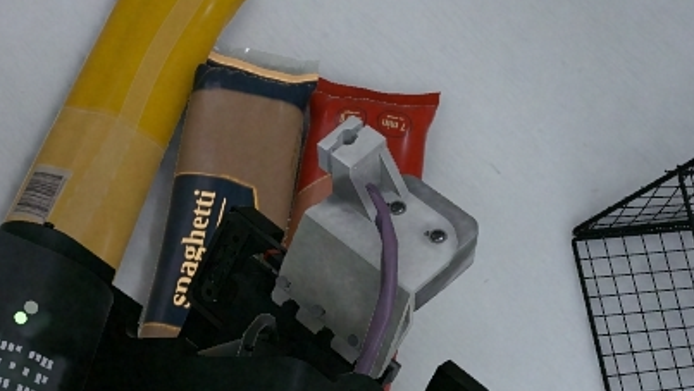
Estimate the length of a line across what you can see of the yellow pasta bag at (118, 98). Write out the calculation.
True size ≈ 7.2 cm
Edges: (76, 78), (175, 126)
Apparent size = √((175 − 76)² + (126 − 78)²) = 110 px
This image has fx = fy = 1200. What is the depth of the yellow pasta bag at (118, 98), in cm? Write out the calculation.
Depth = focal length × true size / apparent size = 1200 × 7.2 / 110 = 78.5 cm
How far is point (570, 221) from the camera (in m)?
0.787
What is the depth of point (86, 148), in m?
0.746
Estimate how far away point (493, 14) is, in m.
0.851
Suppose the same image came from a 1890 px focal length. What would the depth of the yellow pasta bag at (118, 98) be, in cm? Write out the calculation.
Depth = focal length × true size / apparent size = 1890 × 7.2 / 110 = 123.7 cm
